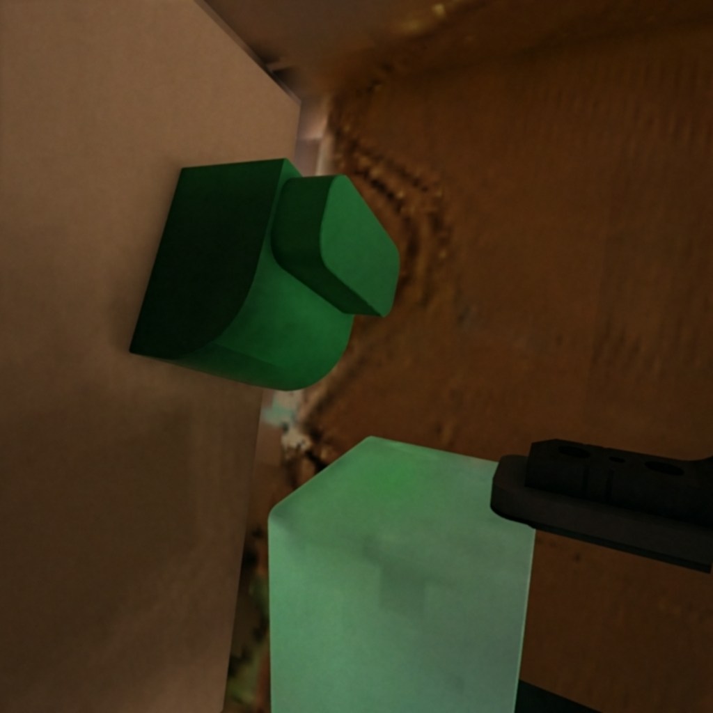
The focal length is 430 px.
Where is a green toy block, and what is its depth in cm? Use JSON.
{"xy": [241, 238], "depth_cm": 12.1}
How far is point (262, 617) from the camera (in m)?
0.192
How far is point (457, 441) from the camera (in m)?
0.162
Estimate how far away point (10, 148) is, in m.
0.098
